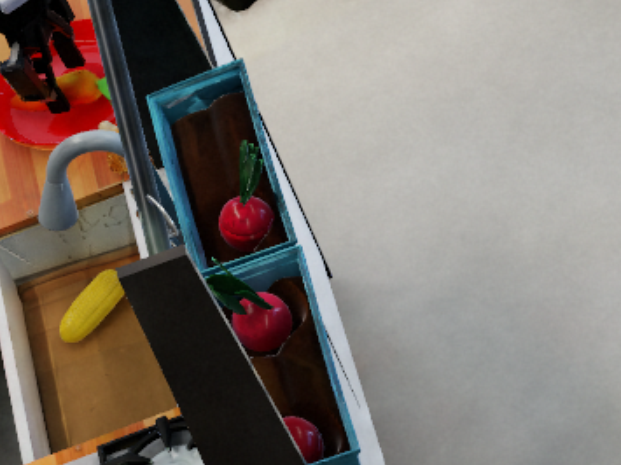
> How far back from the lens is the red radish located at x=270, y=320? Tell me briefly.
That's 2.89 m.
> Give me the range from the camera to the surface at x=590, y=49. Tell me briefly.
About 4.09 m from the camera.
> quick q: the surface at x=16, y=205 farther from cam than the surface at x=480, y=214? Reply YES or NO.
NO
> Relative to the camera, is the faucet located at x=55, y=217 nearer than the surface at x=341, y=175? Reply YES or NO.
YES
> What's the distance from my viewpoint to the yellow corn located at x=81, y=315? Tell me briefly.
3.30 m, roughly.
> Depth of the surface at x=417, y=77 from the viewer? Tell me briefly.
The depth is 4.15 m.
> How far back from the lens is the surface at x=361, y=83? Tell me briefly.
I'd estimate 4.17 m.
> What's the depth of the surface at x=307, y=100 in this frame? Tell me briefly.
Close to 4.18 m.
